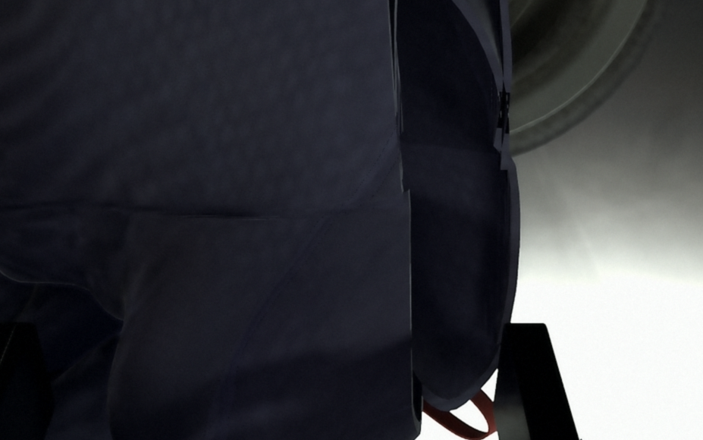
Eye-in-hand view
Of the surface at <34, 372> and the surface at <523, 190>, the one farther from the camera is the surface at <523, 190>.
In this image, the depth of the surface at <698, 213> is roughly 231mm.
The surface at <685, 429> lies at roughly 241mm from the camera.
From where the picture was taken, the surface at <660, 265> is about 233mm away.
